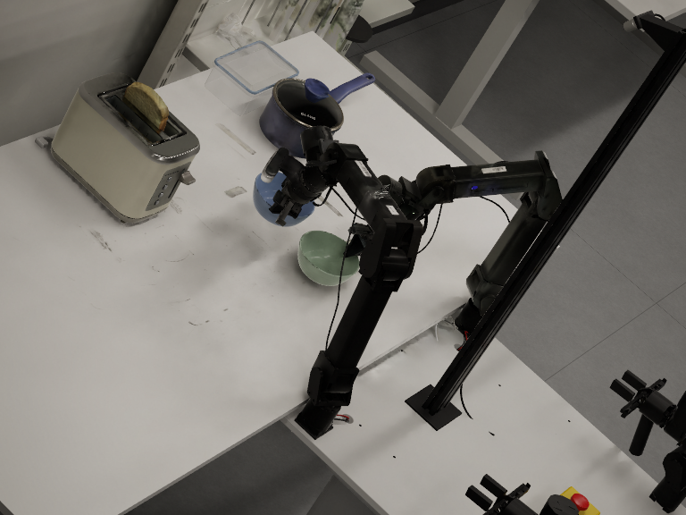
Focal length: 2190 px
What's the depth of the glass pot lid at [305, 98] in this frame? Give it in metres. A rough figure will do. 4.8
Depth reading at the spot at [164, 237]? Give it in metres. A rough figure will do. 4.3
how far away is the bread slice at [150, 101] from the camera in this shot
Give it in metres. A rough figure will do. 4.3
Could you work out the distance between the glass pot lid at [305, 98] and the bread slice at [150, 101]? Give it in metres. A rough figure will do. 0.6
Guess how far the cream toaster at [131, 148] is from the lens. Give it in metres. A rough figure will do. 4.2
